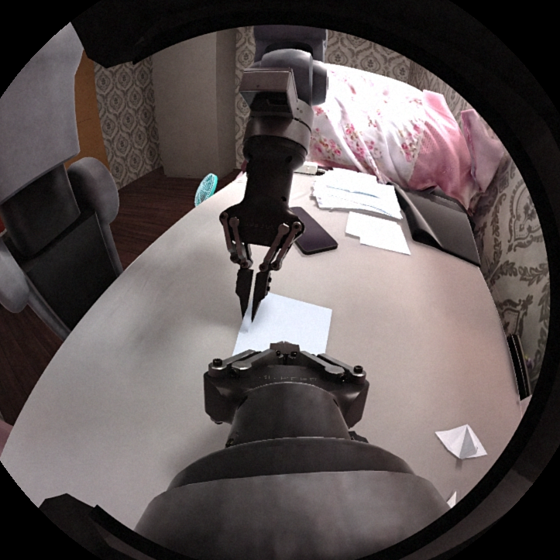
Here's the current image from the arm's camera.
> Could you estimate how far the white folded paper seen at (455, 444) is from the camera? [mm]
152 millimeters
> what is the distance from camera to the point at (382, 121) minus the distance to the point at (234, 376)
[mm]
412 millimeters
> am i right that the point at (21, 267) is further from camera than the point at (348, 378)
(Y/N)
Y
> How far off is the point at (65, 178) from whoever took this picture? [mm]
197 millimeters
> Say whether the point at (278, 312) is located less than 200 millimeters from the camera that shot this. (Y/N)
N
